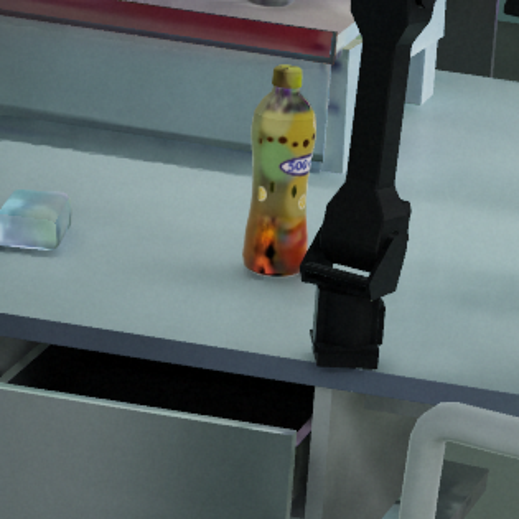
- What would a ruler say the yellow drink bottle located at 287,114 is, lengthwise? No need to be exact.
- 20 centimeters.
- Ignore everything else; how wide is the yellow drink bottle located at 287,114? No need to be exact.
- 6 centimeters.
